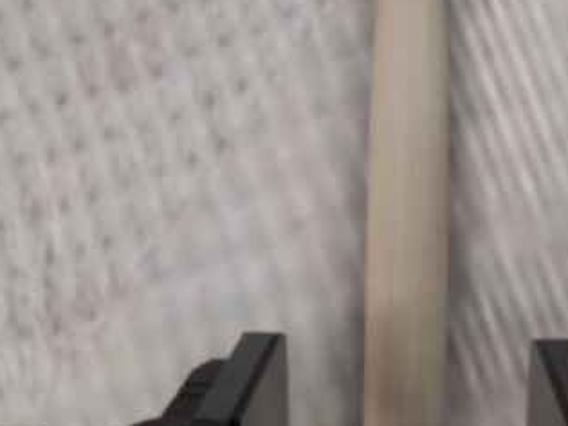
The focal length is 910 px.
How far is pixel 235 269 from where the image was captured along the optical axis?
204mm

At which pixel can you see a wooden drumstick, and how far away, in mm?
(401, 0), 186 mm

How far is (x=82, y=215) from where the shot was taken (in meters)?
0.21

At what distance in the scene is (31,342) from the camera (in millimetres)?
209

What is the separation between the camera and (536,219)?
0.20 metres

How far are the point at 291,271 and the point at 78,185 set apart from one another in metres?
0.05

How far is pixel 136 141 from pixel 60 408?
6.1cm

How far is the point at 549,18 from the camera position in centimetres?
19.6

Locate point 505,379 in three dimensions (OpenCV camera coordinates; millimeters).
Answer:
(48, 36, 194)

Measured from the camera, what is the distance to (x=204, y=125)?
20.6 cm

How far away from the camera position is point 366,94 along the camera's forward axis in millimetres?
201

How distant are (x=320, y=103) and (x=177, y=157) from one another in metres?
0.03

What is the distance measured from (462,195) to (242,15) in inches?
2.51

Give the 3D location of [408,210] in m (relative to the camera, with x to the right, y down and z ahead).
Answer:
(0.025, -0.001, 0.182)

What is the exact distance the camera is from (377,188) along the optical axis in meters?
0.19
